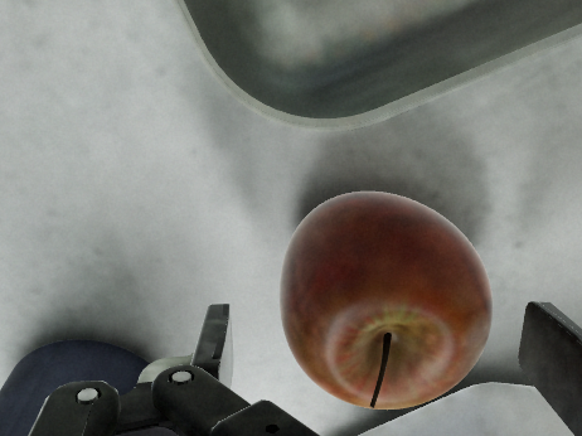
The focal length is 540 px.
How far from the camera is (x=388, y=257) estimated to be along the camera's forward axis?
14.2 centimetres

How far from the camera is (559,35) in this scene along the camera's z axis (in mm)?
171

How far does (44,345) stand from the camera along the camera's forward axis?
210 millimetres

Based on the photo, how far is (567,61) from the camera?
168mm

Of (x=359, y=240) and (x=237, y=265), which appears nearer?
(x=359, y=240)

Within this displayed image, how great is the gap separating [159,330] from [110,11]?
11.9cm

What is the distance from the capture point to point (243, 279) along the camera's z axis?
20.2 cm

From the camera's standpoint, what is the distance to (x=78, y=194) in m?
0.184

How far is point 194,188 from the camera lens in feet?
0.605

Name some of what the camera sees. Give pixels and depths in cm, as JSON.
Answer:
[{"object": "red apple", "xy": [347, 279], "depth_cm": 14.2}]

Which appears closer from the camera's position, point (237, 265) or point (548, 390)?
point (548, 390)

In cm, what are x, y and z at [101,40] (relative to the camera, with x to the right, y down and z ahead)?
(-5.8, -5.4, 16.2)

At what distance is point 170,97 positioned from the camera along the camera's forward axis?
170mm

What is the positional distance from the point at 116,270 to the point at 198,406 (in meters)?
0.110

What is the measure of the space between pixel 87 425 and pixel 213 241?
103mm

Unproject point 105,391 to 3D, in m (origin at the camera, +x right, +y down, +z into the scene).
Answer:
(-0.037, 0.035, 0.105)

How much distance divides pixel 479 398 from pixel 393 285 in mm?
99

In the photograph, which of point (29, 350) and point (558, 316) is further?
point (29, 350)
